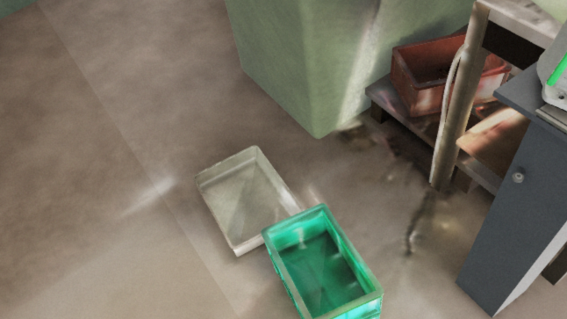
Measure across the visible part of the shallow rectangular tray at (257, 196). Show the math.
Actual size ~ 28.3 cm
Edge pixels: (214, 217), (281, 179)
Size in the image = sqrt((281 - 214)**2 + (217 - 179)**2) = 77 px
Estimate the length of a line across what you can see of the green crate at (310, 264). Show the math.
Actual size ~ 19.8 cm
Edge pixels: (288, 287), (357, 251)
Size in the image = sqrt((357 - 288)**2 + (287 - 251)**2) = 78 px
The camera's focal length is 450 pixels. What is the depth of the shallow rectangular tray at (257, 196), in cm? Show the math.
Distance = focal length * actual size / size in the image = 450 * 28.3 / 77 = 165.4 cm
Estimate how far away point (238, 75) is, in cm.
203.4
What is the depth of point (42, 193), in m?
1.831
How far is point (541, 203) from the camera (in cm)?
84.3
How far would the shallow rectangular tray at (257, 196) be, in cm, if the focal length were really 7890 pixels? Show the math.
Distance = focal length * actual size / size in the image = 7890 * 28.3 / 77 = 2899.8 cm
